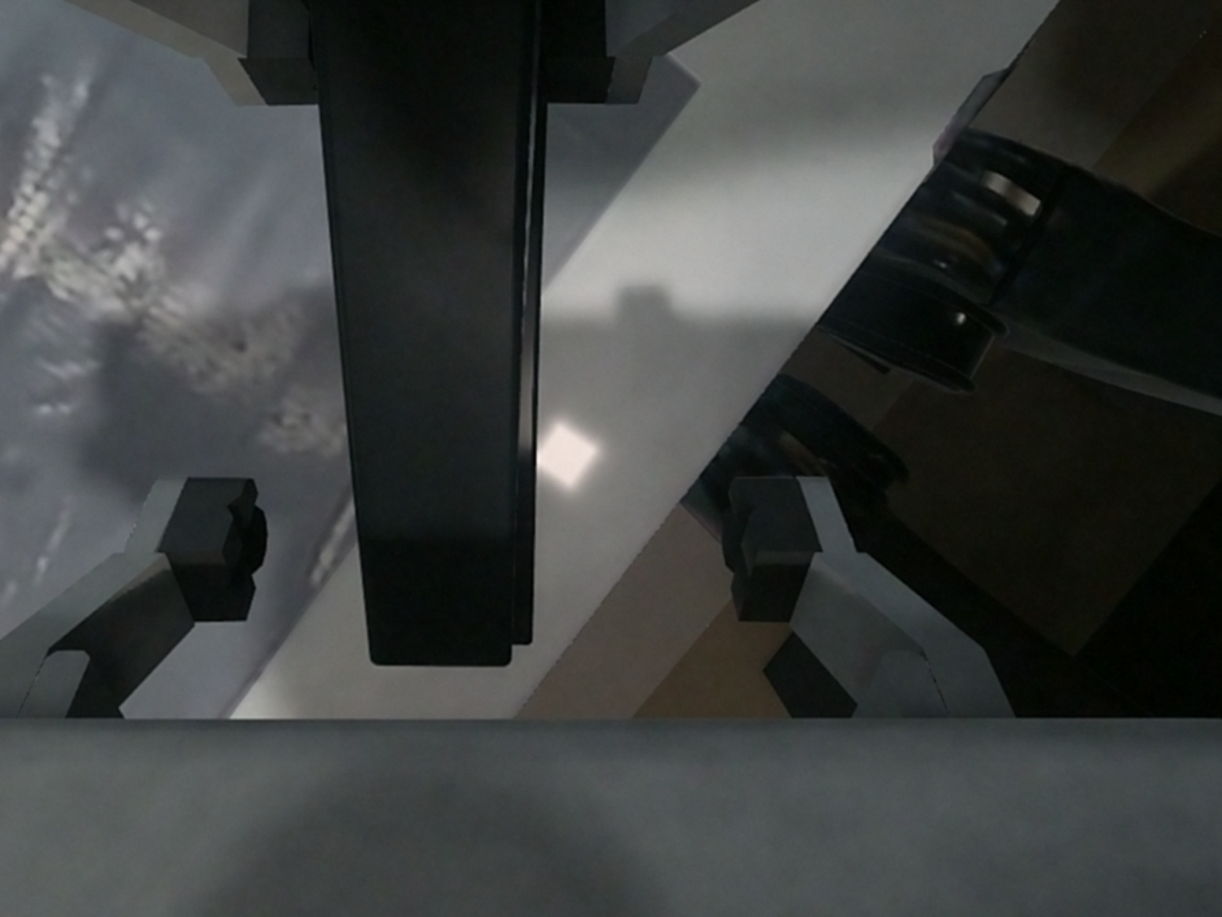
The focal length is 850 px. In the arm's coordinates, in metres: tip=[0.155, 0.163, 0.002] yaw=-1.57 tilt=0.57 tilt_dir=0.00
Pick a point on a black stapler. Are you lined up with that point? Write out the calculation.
Black stapler: pixel (400, 137)
Spot straight below the gripper: (495, 485)
Error right in the image ≈ -0.012 m
Error up in the image ≈ 0.055 m
Image right, in the arm's axes = (cos(yaw), sin(yaw)) = (cos(-1.57), sin(-1.57)) = (0.001, -1.000)
Image up, in the arm's axes = (-sin(yaw), cos(yaw)) = (1.000, 0.001)
Move = error right × image right + error up × image up = -0.012 × (0.001, -1.000) + 0.055 × (1.000, 0.001) = (0.055, 0.012) m
Target = tip + move = (0.155, 0.163) + (0.055, 0.012) = (0.210, 0.175) m
Length of the move = √(0.055² + 0.012²) = 0.056 m
Lined up (within 0.02 m)? 0.056 ≥ 0.02, so no
